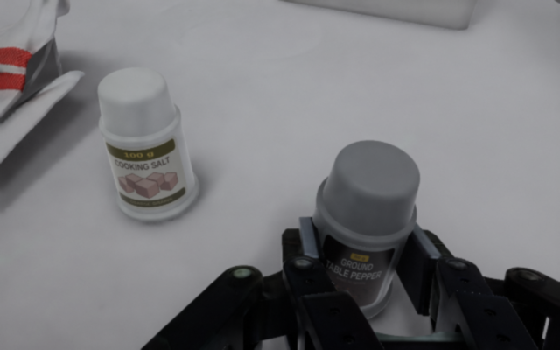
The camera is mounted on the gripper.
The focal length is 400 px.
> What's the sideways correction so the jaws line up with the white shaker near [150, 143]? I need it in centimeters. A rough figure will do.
9 left
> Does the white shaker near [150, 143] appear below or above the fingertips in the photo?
above
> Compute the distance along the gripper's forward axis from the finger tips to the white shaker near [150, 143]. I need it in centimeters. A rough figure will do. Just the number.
2
